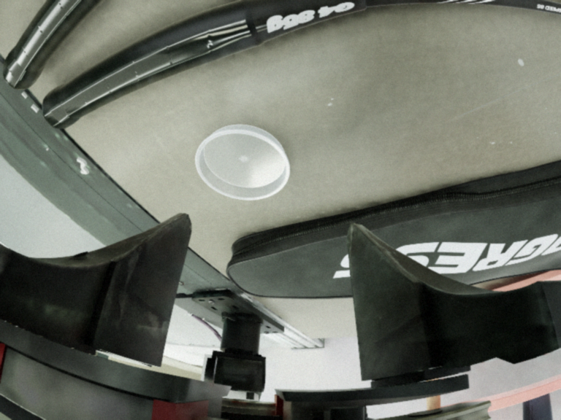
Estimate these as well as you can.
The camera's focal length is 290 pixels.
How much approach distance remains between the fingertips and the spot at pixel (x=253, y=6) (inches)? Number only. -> 1.9
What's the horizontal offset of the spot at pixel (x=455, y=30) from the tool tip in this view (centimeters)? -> right 9.5
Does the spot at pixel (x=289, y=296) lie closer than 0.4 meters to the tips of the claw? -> yes
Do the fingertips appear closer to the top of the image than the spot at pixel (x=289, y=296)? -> yes
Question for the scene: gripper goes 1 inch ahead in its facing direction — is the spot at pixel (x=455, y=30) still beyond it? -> yes
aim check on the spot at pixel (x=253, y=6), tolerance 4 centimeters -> no
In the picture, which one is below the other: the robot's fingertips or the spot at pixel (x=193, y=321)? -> the spot at pixel (x=193, y=321)
